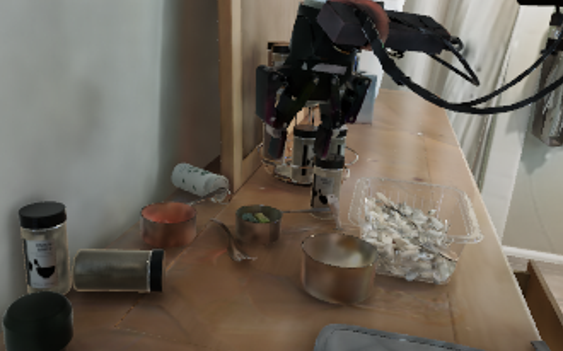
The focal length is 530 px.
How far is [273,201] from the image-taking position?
833mm

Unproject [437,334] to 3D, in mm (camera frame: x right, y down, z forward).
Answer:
(149, 154, 533)

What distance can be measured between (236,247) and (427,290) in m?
0.227

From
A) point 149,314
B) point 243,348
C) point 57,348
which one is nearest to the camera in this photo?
point 57,348

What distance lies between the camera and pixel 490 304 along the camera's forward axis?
0.598 m

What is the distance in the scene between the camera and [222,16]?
0.766 m

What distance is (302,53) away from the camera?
1.822 feet

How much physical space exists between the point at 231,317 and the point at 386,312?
0.528 ft

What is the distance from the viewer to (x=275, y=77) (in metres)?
0.550

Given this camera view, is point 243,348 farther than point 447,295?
No

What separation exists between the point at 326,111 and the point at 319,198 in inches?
7.35

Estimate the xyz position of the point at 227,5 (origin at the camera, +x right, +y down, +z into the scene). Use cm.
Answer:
(-7.9, -24.5, 76.0)

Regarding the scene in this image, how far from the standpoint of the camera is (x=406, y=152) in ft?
3.872

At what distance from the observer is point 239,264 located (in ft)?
2.066

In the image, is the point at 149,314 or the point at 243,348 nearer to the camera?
the point at 243,348

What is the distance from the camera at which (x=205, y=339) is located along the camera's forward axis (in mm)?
489

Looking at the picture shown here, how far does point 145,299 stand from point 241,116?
38.7 cm
